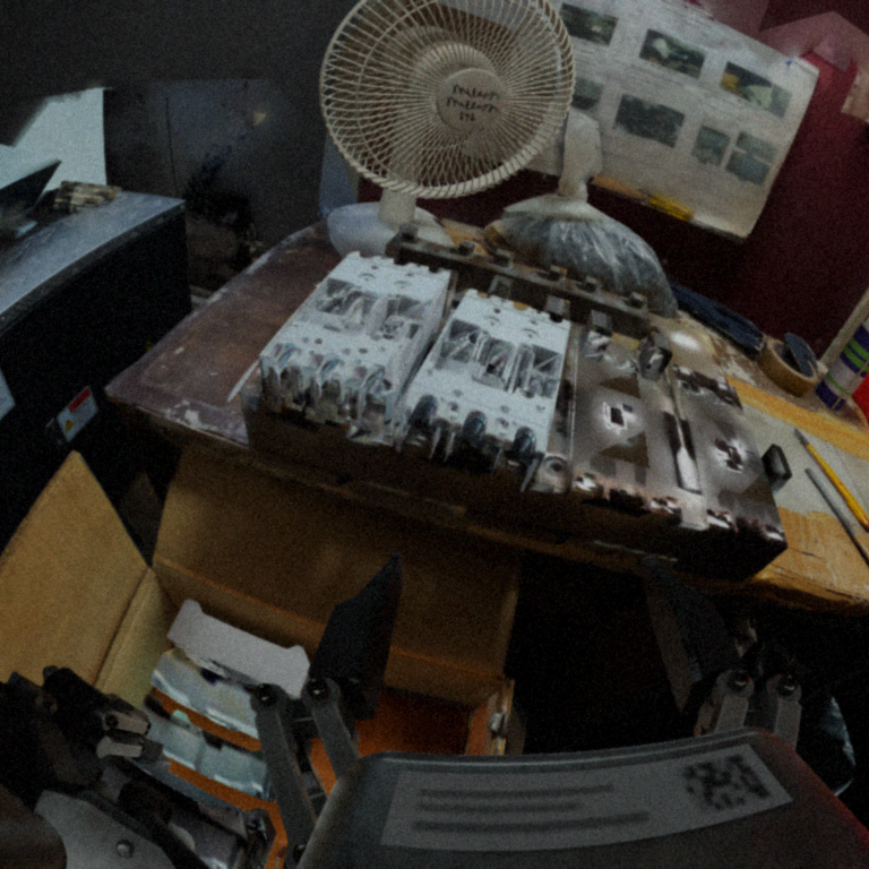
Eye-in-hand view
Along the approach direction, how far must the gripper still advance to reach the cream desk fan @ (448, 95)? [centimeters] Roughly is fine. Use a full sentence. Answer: Along where the gripper points, the separation between its tips and the cream desk fan @ (448, 95) is 30 cm.
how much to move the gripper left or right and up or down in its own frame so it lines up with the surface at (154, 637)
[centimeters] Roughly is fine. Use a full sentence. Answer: Aligning the claw with the surface at (154, 637) in the tool frame takes 33 cm left and 20 cm down.
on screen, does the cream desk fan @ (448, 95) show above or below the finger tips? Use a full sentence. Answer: In the camera image, the cream desk fan @ (448, 95) is above the finger tips.
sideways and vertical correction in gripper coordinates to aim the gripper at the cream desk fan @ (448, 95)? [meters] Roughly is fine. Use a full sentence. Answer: The in-plane displacement from the gripper axis to the cream desk fan @ (448, 95) amounts to 0.06 m left and 0.25 m up.
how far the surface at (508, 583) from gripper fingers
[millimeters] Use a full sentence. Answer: The Euclidean distance from the gripper fingertips to the surface at (508, 583) is 201 mm.
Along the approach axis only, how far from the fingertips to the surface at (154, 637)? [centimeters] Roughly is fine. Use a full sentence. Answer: To be level with the surface at (154, 637), the gripper must still advance 9 cm.
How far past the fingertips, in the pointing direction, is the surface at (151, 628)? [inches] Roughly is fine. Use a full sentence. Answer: Moving straight along its axis, the tool tip reaches the level of the surface at (151, 628) after 3 in.
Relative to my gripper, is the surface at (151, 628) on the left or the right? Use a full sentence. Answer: The surface at (151, 628) is positioned to the gripper's left.
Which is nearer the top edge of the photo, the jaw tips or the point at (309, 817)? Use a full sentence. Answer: The jaw tips are nearer the top of the photo than the point at (309, 817).
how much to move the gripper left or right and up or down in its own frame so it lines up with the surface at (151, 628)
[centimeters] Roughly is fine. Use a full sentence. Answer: To center the surface at (151, 628) on the tool axis, the gripper moves 32 cm left and 18 cm down.
